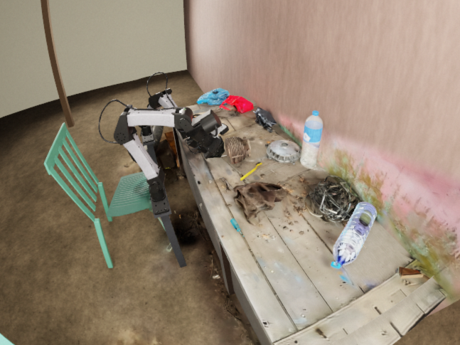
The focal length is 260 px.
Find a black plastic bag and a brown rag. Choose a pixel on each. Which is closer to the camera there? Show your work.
Black plastic bag: at (267, 119), depth ~ 166.3 cm
Brown rag: at (251, 194), depth ~ 115.1 cm
Comparison: 115.1 < 166.3
Closer to the camera: brown rag
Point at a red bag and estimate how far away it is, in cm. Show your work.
Position in the image: (245, 104)
Opposite edges: (224, 100), (253, 108)
Size in pixels = sqrt((253 - 224)**2 + (108 - 100)**2) = 30 px
Physical size ~ 22.5 cm
Distance = focal length * physical size / size in pixels = 260 * 22.5 / 30 = 195.0 cm
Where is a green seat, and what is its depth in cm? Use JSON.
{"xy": [131, 190], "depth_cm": 139.4}
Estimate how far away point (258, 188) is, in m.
1.179
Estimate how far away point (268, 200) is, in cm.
111.2
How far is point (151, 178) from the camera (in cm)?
101.2
